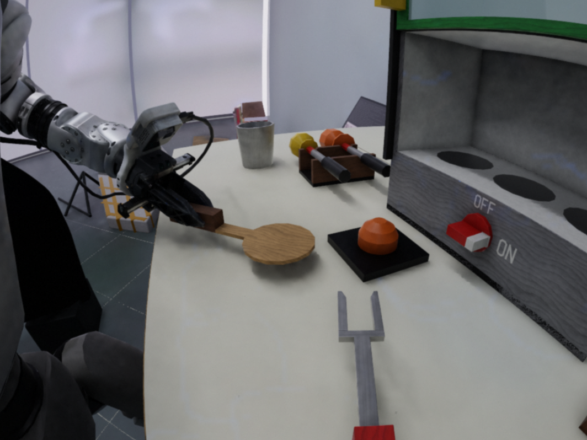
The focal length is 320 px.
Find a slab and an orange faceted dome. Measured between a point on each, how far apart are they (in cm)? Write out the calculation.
Slab: at (407, 257), depth ~ 29.9 cm
Orange faceted dome: at (380, 239), depth ~ 29.5 cm
Difference across the image ~ 3.2 cm
Depth difference = 29.9 - 29.5 = 0.4 cm
Total distance = sqrt(difference across the image**2 + depth difference**2) = sqrt(3.2**2 + 0.4**2) = 3.2 cm
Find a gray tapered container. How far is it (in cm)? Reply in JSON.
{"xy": [262, 138], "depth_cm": 51.6}
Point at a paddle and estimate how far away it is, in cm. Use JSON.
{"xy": [291, 236], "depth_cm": 30.1}
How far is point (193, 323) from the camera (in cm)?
23.1
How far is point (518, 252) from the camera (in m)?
0.237
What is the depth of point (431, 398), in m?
0.178
